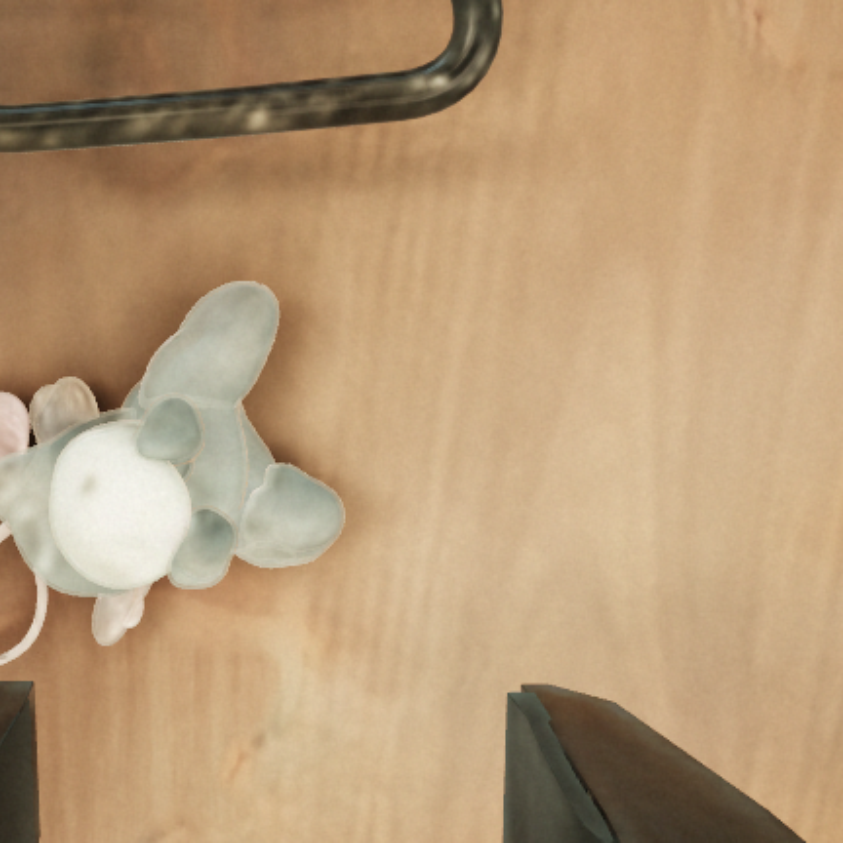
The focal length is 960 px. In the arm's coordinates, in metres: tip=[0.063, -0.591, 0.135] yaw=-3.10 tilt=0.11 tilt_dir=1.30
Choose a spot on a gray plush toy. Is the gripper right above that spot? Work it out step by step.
Gray plush toy: pixel (94, 482)
Spot straight below the gripper: (293, 511)
Gap right in the picture ≈ -0.037 m
Gap up in the picture ≈ 0.012 m
Picture right, in the arm's axes = (cos(yaw), sin(yaw)) = (cos(-3.10), sin(-3.10)) = (-0.999, -0.042)
Picture up, in the arm's axes = (-sin(yaw), cos(yaw)) = (0.042, -0.999)
Move = gap right × picture right + gap up × picture up = -0.037 × (-0.999, -0.042) + 0.012 × (0.042, -0.999) = (0.037, -0.010) m
Goal = tip + move = (0.063, -0.591) + (0.037, -0.010) = (0.100, -0.601) m
Length of the move = √(0.037² + (-0.010)²) = 0.038 m
Lined up (within 0.02 m)? 0.038 ≥ 0.02, so no
